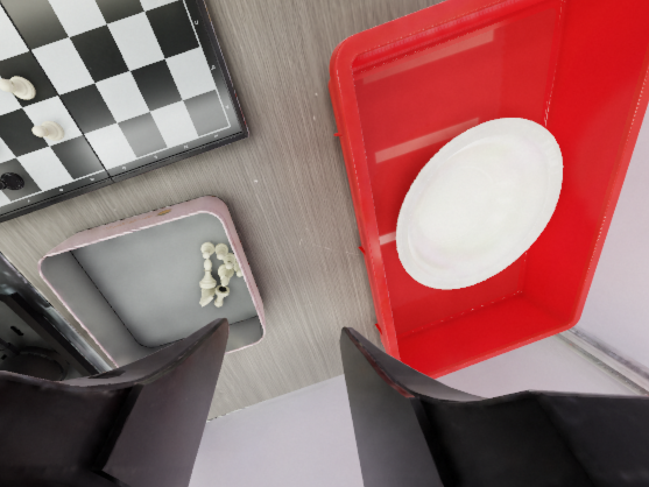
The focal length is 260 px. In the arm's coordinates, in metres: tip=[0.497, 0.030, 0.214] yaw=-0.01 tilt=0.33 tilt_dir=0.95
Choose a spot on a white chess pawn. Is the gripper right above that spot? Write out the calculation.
White chess pawn: pixel (14, 85)
Going straight down, the gripper lands at: (260, 212)
Error right in the picture ≈ -0.189 m
Error up in the picture ≈ 0.118 m
Picture right, in the arm's axes = (cos(yaw), sin(yaw)) = (cos(-0.01), sin(-0.01)) = (1.000, -0.010)
Picture up, in the arm's axes = (-sin(yaw), cos(yaw)) = (0.010, 1.000)
Move = error right × picture right + error up × picture up = -0.189 × (1.000, -0.010) + 0.118 × (0.010, 1.000) = (-0.188, 0.120) m
New position = tip + move = (0.497, 0.030) + (-0.188, 0.120) = (0.309, 0.150) m
Distance to move = √((-0.188)² + 0.120²) = 0.223 m
Lined up (within 0.02 m)? 0.223 ≥ 0.02, so no
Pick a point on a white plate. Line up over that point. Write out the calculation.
White plate: pixel (484, 176)
Going straight down, the gripper lands at: (260, 212)
Error right in the picture ≈ 0.291 m
Error up in the picture ≈ 0.042 m
Picture right, in the arm's axes = (cos(yaw), sin(yaw)) = (cos(-0.01), sin(-0.01)) = (1.000, -0.010)
Picture up, in the arm's axes = (-sin(yaw), cos(yaw)) = (0.010, 1.000)
Move = error right × picture right + error up × picture up = 0.291 × (1.000, -0.010) + 0.042 × (0.010, 1.000) = (0.291, 0.039) m
New position = tip + move = (0.497, 0.030) + (0.291, 0.039) = (0.788, 0.069) m
Distance to move = √(0.291² + 0.039²) = 0.294 m
Lined up before moving (within 0.02 m)? 0.294 ≥ 0.02, so no
